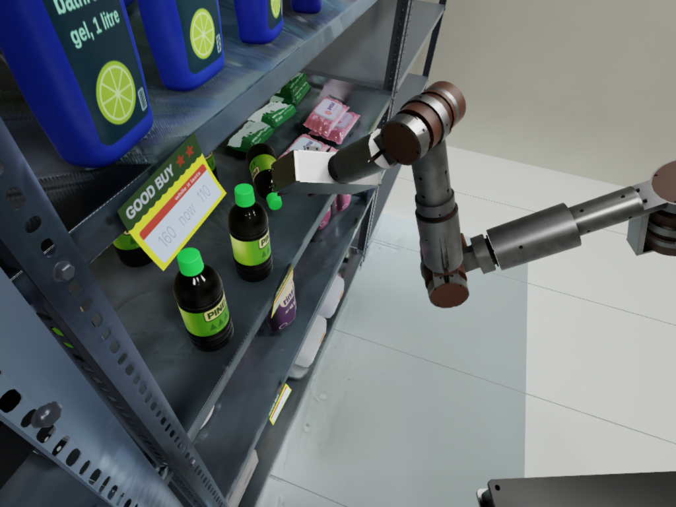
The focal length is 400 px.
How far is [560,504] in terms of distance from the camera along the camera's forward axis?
961mm

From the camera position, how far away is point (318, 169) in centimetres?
55.1

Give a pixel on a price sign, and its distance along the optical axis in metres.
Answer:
(185, 201), 0.351 metres

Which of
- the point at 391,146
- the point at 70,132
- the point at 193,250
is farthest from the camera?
the point at 193,250

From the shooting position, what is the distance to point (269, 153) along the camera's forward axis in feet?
3.000

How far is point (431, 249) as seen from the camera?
1.871ft

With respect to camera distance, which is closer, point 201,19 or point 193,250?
point 201,19

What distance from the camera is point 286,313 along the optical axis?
3.467 ft

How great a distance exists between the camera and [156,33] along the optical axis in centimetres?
35.5

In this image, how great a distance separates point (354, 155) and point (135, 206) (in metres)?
0.274

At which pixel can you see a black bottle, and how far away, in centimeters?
(249, 251), 66.8 centimeters

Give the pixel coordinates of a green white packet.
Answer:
(260, 128)

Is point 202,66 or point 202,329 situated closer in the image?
point 202,66

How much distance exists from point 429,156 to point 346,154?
10.5cm

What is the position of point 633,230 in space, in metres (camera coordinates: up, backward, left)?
(0.038, -0.661, -0.490)

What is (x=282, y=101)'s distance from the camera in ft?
3.911

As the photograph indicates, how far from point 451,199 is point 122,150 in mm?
380

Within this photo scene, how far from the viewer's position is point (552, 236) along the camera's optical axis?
2.000 ft

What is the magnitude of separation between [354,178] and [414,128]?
5.04 inches

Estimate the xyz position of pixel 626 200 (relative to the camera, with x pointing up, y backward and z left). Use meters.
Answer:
(0.077, -0.581, -0.420)
